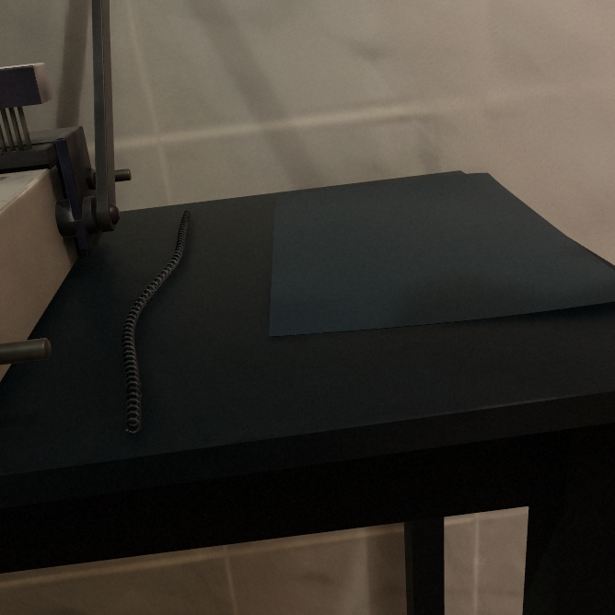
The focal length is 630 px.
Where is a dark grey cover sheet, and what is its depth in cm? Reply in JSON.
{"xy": [454, 224], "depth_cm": 51.0}
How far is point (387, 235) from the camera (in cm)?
50.2
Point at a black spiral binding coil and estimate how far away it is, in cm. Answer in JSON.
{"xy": [165, 277], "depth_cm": 45.4}
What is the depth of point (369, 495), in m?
0.33
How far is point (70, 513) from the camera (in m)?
0.33
